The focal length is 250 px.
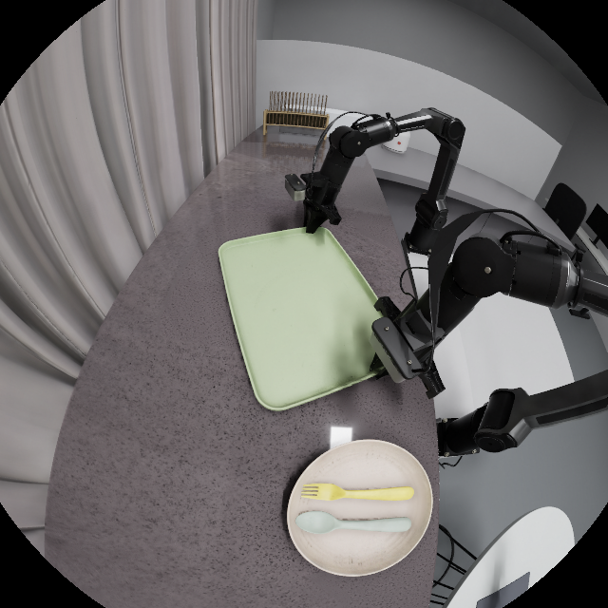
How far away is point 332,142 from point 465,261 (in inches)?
14.84

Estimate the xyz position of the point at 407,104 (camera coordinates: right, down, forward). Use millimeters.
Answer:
(637, -1230, 1109)

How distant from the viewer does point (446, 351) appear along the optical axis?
0.533 meters

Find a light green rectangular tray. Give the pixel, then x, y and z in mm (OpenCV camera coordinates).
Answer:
(293, 304), at (-20, 1, 449)

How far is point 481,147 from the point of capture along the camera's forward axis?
1201 mm

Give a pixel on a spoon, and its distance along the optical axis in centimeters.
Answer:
[313,526], 22.6 centimeters

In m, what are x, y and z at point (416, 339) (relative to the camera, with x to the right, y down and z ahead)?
(0.120, 0.038, 0.246)

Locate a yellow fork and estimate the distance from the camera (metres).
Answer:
(326,493), 0.259 metres

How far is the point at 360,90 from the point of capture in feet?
3.571

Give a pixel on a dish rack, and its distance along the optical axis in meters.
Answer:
(288, 115), 1.049 meters

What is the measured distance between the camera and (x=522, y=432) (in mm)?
224

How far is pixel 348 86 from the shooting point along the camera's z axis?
107.9 cm

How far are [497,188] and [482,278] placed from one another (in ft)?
5.551

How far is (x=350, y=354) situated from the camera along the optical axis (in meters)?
0.397

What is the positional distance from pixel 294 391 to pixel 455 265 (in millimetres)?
271

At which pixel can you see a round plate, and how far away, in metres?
(345, 544), 0.214 metres

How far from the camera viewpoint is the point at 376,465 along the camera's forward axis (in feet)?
0.941

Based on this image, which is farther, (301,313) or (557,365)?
(557,365)

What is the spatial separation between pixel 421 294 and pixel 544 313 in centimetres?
61.2

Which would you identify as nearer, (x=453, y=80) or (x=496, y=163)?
(x=453, y=80)

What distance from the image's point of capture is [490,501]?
77.2cm
